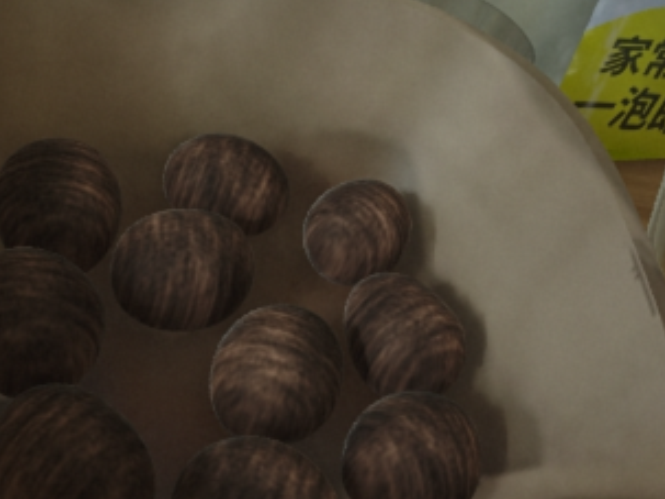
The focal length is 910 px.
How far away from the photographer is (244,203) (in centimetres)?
33.5

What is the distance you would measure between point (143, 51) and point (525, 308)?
0.574ft

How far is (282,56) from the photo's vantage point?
363 mm

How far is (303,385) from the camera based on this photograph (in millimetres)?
279

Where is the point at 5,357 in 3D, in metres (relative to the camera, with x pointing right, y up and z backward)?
(-0.092, -0.030, -0.260)

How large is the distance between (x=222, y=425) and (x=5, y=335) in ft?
0.237

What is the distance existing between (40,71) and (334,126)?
0.382 ft

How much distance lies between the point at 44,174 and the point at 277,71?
0.108 meters

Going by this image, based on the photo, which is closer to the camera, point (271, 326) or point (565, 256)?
point (271, 326)

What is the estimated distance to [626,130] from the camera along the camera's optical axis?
490mm

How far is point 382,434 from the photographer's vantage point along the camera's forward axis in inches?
10.66

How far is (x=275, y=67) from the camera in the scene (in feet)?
1.197

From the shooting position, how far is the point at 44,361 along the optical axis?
26.3 cm

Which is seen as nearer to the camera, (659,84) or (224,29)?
(224,29)

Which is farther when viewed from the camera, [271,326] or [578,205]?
[578,205]

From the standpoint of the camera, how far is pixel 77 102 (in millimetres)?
349

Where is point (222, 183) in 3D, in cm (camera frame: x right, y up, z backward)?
(-4.0, 2.4, -33.2)
